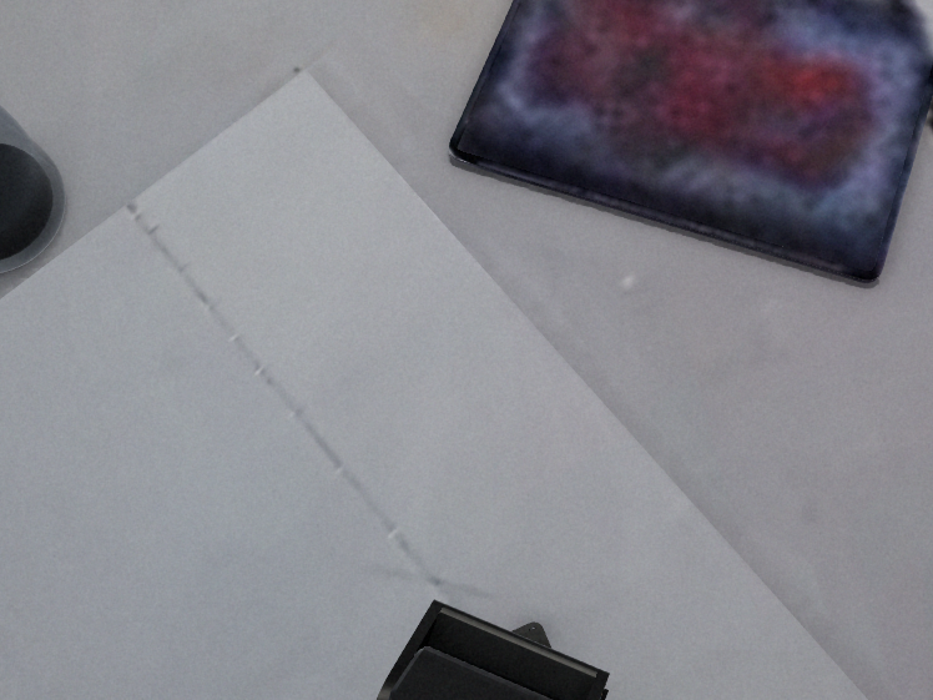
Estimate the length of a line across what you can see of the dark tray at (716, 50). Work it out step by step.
Physical size ≈ 25.3 cm
Opposite edges: (505, 19), (919, 142)
Size in the image = √((919 - 505)² + (142 - 19)²) = 432 px
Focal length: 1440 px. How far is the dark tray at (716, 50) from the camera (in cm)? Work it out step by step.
Distance from the camera = focal length × physical size / size in the image = 1440 × 25.3 / 432 = 84.3 cm
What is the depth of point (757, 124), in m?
0.833
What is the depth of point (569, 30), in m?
0.860
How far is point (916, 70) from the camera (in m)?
0.845
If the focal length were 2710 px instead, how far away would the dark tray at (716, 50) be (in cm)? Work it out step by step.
Distance from the camera = focal length × physical size / size in the image = 2710 × 25.3 / 432 = 158.7 cm
